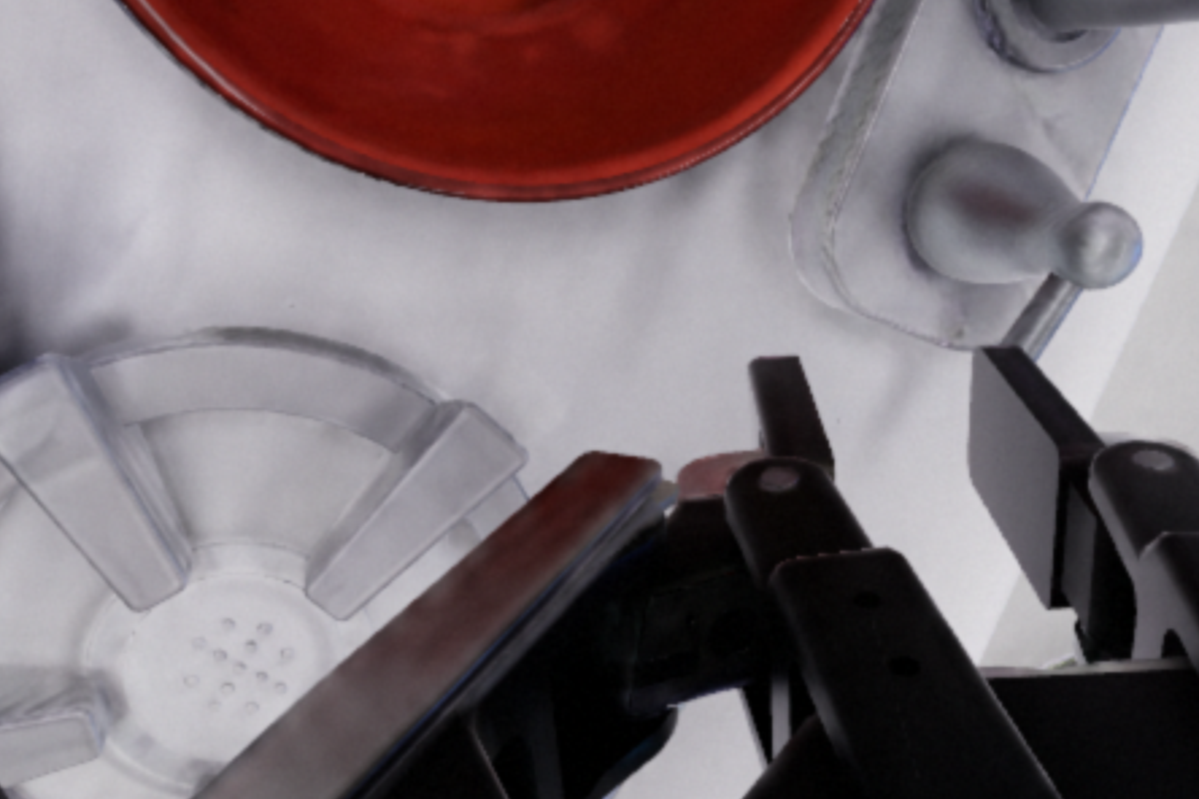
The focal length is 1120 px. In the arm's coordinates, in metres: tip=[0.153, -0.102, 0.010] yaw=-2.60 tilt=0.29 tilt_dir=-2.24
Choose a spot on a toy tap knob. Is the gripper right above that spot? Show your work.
Toy tap knob: at (1027, 219)
Going straight down, the gripper lands at: (706, 300)
Offset right in the image ≈ 0.046 m
Offset up in the image ≈ 0.020 m
Image right, in the arm's axes = (cos(yaw), sin(yaw)) = (cos(-2.60), sin(-2.60)) = (-0.857, -0.516)
Image up, in the arm's axes = (-sin(yaw), cos(yaw)) = (0.516, -0.857)
Move = offset right × image right + offset up × image up = 0.046 × (-0.857, -0.516) + 0.020 × (0.516, -0.857) = (-0.029, -0.041) m
Goal = tip + move = (0.153, -0.102) + (-0.029, -0.041) = (0.124, -0.143) m
Distance to move = √((-0.029)² + (-0.041)²) = 0.050 m
Lined up (within 0.02 m)? 0.050 ≥ 0.02, so no
